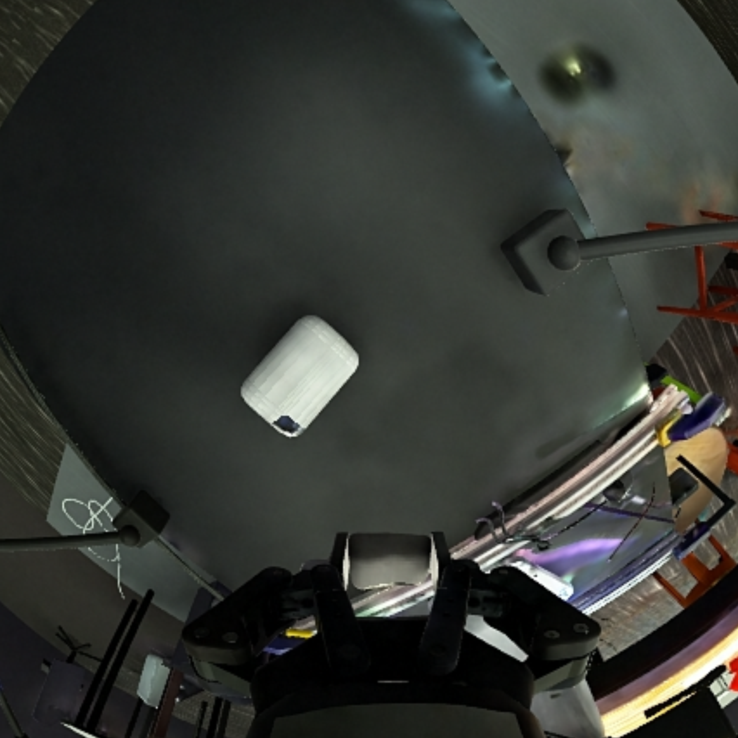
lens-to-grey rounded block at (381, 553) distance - 0.173 meters
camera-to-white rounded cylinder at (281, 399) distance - 0.247 meters
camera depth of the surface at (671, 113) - 0.819 meters
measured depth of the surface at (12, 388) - 1.200 meters
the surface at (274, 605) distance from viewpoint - 0.132 meters
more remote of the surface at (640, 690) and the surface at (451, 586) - The surface at (640, 690)
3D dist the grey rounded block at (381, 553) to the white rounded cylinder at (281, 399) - 0.122 meters
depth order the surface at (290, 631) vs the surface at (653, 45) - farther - The surface at (653, 45)
